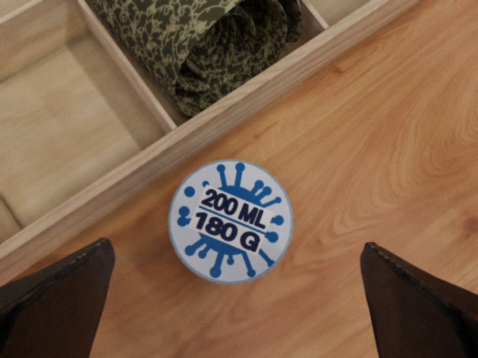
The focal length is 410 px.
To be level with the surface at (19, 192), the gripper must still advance 8.2 centimeters.
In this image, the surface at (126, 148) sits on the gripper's left.
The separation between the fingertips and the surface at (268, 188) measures 5.8 centimeters.
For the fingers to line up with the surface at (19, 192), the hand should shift 13.8 centimeters left.
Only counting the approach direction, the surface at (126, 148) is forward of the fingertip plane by 11.0 centimeters.
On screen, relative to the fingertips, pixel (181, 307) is lower.
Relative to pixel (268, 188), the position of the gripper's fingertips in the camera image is lower.
